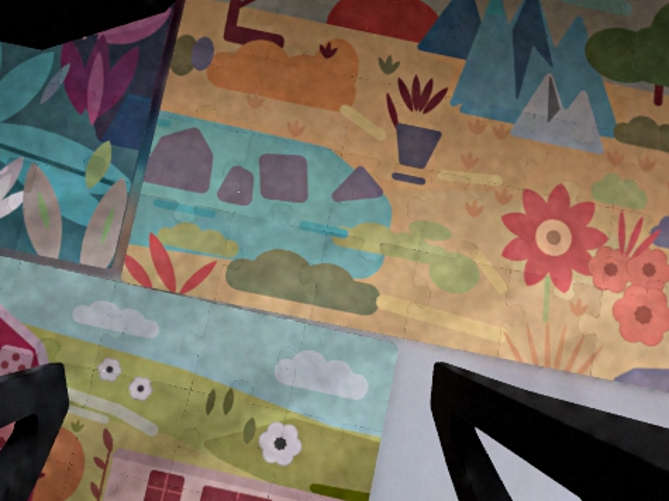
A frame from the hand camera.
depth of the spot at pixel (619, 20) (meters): 0.28
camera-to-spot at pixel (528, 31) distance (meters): 0.27
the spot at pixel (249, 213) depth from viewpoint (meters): 0.24
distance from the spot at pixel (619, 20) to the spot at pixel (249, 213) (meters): 0.24
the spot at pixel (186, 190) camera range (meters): 0.23
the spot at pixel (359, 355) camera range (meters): 0.24
